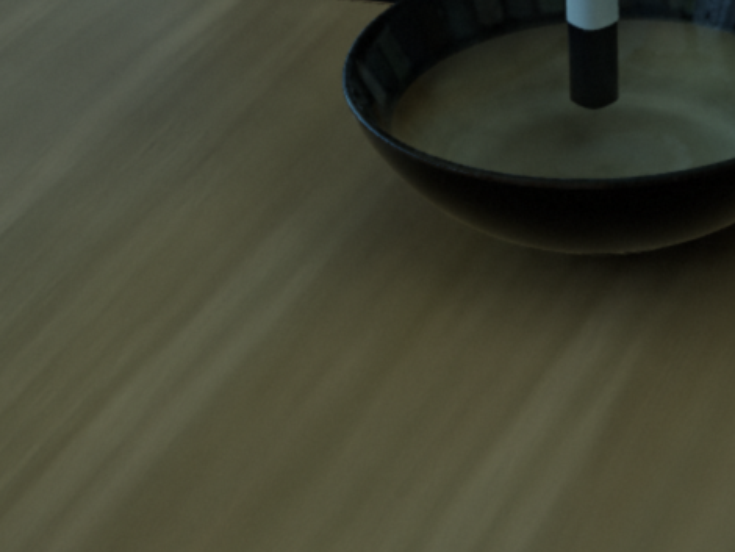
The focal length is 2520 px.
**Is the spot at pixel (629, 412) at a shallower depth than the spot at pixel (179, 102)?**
Yes.

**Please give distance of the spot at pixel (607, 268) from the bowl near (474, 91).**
11.9 centimetres.

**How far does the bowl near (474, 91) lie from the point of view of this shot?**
104.0 centimetres.

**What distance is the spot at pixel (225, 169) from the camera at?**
104.9 centimetres.

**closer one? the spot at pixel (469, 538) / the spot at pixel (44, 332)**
The spot at pixel (469, 538).

